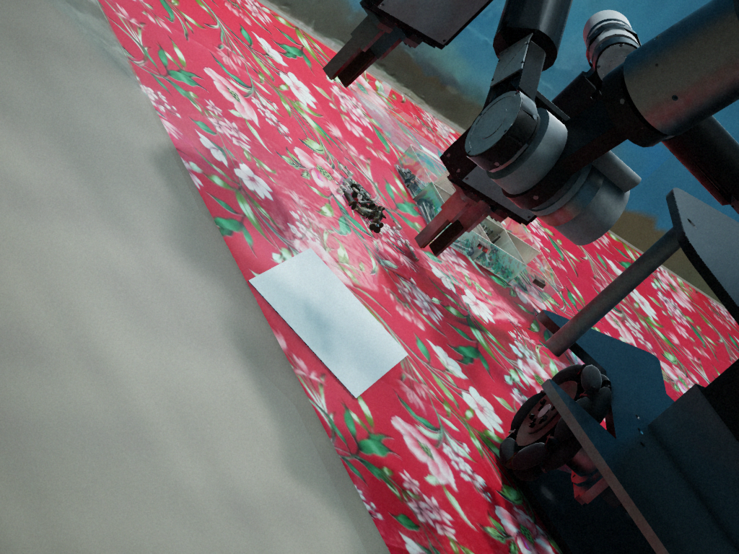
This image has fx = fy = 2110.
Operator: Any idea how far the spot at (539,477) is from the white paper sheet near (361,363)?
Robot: Straight line: 0.26 meters.
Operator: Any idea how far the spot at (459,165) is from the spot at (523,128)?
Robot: Straight line: 0.41 meters.
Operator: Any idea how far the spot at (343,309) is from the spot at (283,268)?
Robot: Straight line: 0.09 meters.
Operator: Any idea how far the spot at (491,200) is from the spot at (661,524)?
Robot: Straight line: 0.53 meters.
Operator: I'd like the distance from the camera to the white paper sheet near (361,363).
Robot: 2.02 meters from the camera.
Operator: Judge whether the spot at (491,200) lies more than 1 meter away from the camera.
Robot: Yes.
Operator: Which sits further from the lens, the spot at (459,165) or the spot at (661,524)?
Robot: The spot at (459,165) is farther.
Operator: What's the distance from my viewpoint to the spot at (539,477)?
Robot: Depth: 2.16 meters.
